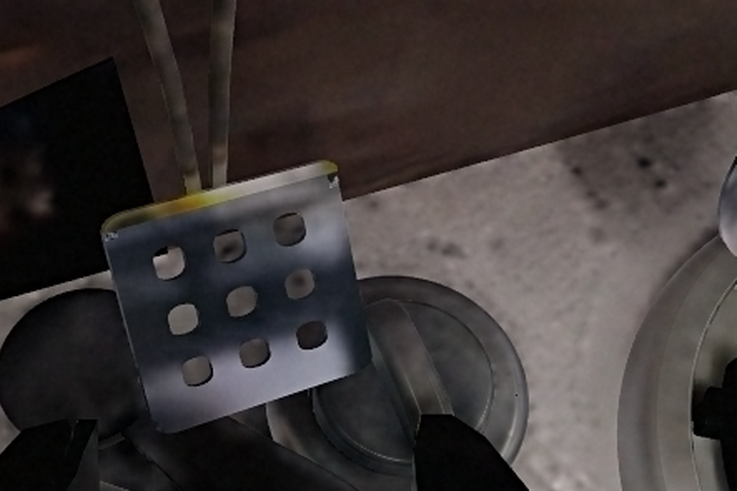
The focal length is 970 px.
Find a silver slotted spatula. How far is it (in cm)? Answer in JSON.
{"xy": [192, 235], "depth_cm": 11.5}
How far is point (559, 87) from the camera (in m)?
0.213
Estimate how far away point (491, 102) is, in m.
0.209
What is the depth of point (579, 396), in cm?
20.5
